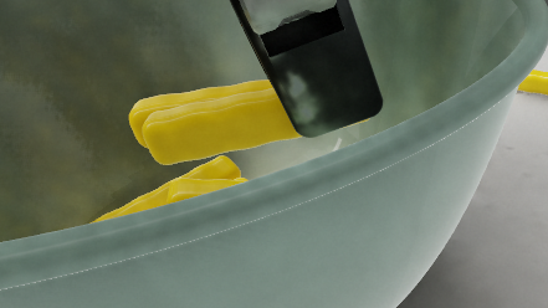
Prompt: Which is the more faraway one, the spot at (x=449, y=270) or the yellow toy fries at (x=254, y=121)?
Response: The spot at (x=449, y=270).

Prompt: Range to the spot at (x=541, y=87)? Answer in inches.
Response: About 9.0 in.

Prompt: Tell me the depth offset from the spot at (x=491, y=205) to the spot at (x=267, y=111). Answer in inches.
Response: About -2.0 in.

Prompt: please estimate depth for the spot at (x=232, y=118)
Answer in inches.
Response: About 4.3 in.

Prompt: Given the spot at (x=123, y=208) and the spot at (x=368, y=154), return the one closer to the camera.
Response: The spot at (x=368, y=154).

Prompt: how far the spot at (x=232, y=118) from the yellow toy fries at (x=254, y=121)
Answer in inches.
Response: About 0.2 in.

